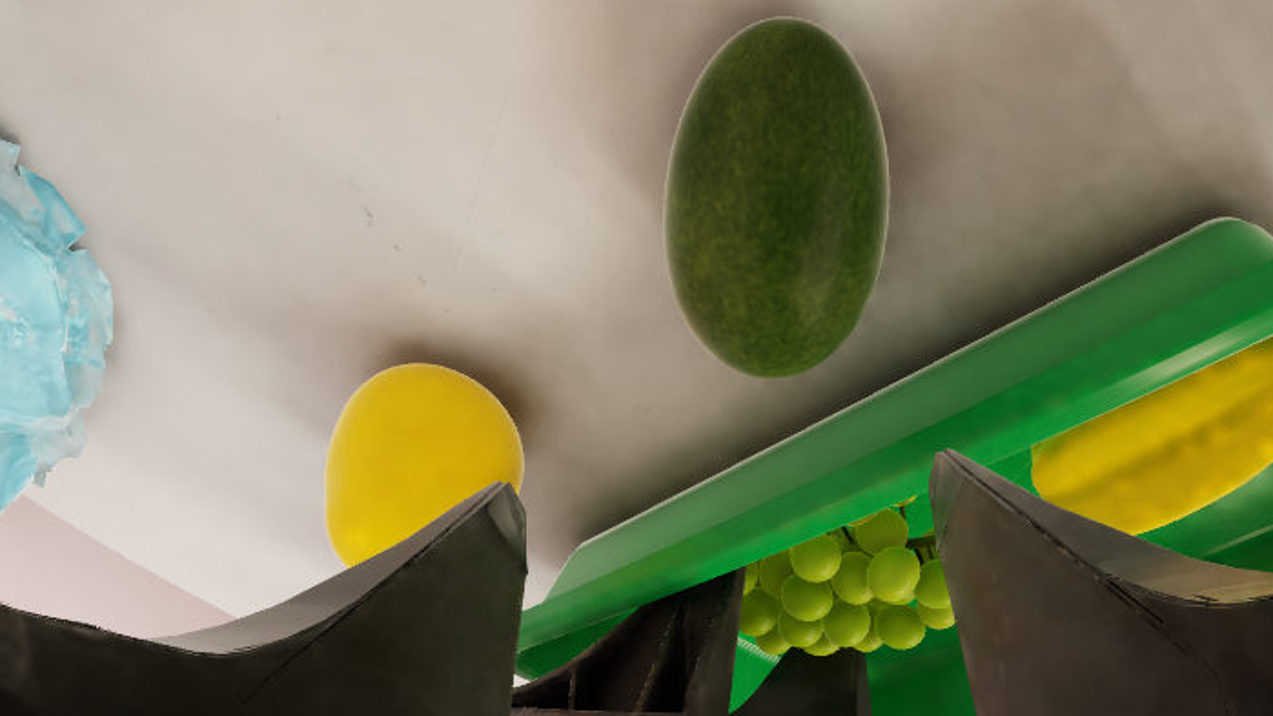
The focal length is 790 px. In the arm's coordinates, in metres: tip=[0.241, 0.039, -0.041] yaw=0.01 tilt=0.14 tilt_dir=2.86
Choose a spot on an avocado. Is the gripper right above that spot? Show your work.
Avocado: pixel (753, 157)
Going straight down, the gripper lands at: (743, 273)
Gap right in the picture ≈ 0.002 m
Gap up in the picture ≈ 0.027 m
Picture right, in the arm's axes = (cos(yaw), sin(yaw)) = (cos(0.01), sin(0.01)) = (1.000, 0.010)
Picture up, in the arm's axes = (-sin(yaw), cos(yaw)) = (-0.010, 1.000)
Move = gap right * picture right + gap up * picture up = 0.002 * (1.000, 0.010) + 0.027 * (-0.010, 1.000) = (0.002, 0.027) m
Target = tip + move = (0.241, 0.039) + (0.002, 0.027) = (0.243, 0.066) m
Distance to move = sqrt(0.002^2 + 0.027^2) = 0.027 m
Lined up (within 0.02 m)? 0.027 >= 0.02, so no
